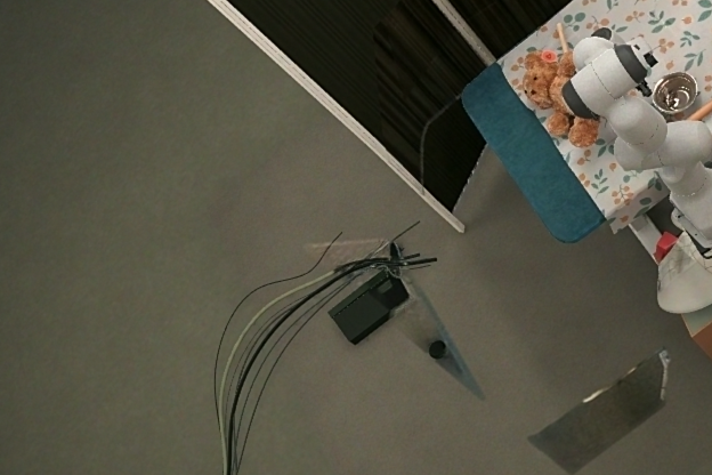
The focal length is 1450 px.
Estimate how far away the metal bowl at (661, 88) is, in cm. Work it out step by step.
Physical size ≈ 13.5 cm
Edges: (657, 109), (691, 76)
Apparent size = √((691 − 657)² + (109 − 76)²) = 47 px
Depth = focal length × physical size ÷ apparent size = 1450 × 13.5 ÷ 47 = 416.5 cm
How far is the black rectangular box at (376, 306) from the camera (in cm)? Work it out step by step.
Physical size ≈ 29.2 cm
Edges: (342, 333), (406, 284)
Apparent size = √((406 − 342)² + (333 − 284)²) = 81 px
Depth = focal length × physical size ÷ apparent size = 1450 × 29.2 ÷ 81 = 522.7 cm
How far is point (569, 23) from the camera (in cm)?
446.5
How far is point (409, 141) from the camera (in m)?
4.834
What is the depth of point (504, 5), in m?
4.854
